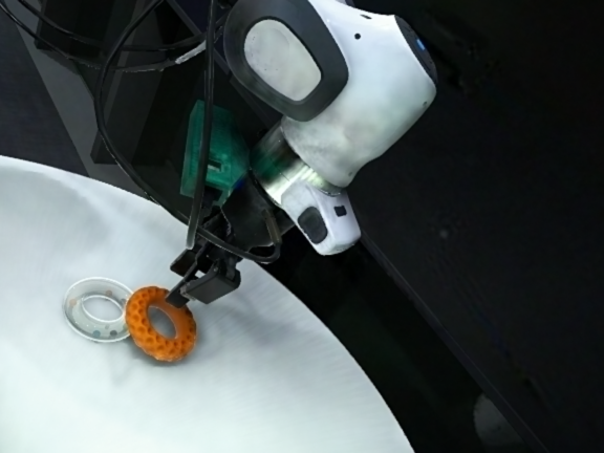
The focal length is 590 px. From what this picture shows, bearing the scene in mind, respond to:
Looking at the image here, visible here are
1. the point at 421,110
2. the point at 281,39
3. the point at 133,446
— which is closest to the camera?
the point at 281,39

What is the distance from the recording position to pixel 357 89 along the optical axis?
0.486 meters

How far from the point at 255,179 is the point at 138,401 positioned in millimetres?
247

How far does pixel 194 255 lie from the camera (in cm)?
65.7

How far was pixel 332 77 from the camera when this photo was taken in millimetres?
475

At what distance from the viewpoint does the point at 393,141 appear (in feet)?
1.708

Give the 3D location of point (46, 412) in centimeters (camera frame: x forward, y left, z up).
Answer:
(52.6, 23.0, -16.8)

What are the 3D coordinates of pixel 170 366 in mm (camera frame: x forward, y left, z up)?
(631, 141, -150)

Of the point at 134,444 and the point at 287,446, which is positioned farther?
the point at 287,446

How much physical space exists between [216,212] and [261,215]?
13.0 centimetres

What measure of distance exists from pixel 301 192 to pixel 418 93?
129 mm

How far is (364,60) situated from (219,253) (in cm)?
23.1

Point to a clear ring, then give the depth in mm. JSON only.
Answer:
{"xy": [96, 333], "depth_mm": 598}

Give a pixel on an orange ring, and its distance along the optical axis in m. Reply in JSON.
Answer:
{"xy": [187, 325], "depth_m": 0.653}

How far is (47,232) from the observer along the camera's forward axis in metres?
0.696

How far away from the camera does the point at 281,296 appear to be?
811 mm

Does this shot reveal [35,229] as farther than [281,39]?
Yes

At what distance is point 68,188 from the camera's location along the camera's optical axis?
77.5 cm

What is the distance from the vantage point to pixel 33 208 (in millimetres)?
715
